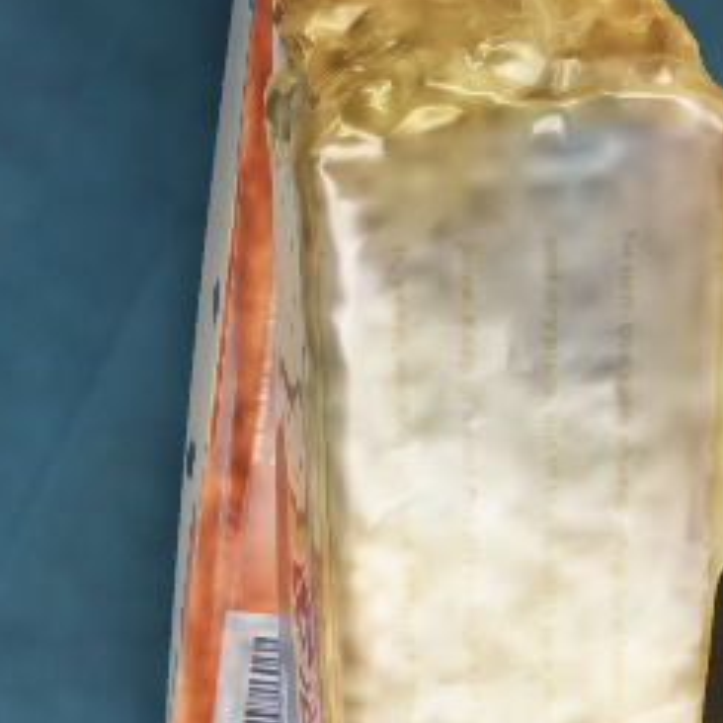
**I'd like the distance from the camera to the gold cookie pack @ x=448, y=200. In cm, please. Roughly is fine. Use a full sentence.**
The distance from the camera to the gold cookie pack @ x=448, y=200 is 16 centimetres.

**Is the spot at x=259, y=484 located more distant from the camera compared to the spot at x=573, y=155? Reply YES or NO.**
YES

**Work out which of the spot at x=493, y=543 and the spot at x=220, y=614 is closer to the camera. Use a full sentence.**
Weighing the spot at x=493, y=543 against the spot at x=220, y=614 for camera distance, the nearer is the spot at x=493, y=543.

